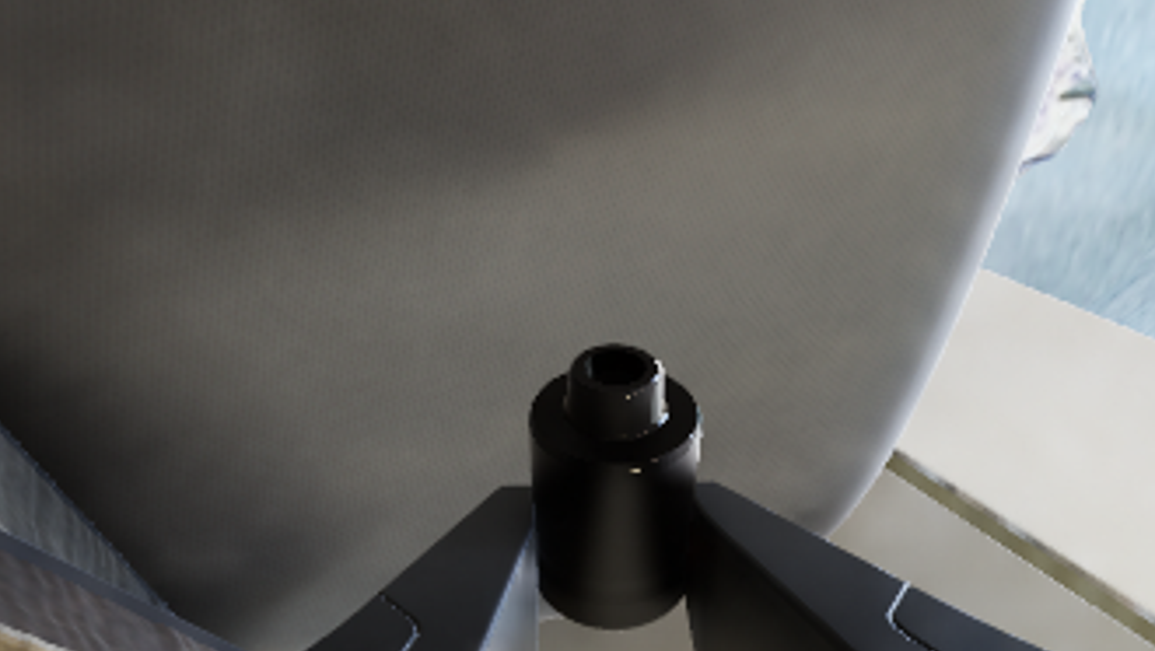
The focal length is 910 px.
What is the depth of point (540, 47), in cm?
16.9
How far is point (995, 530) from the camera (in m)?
0.329
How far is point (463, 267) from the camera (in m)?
0.183
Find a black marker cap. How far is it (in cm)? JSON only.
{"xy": [624, 474], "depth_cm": 8.8}
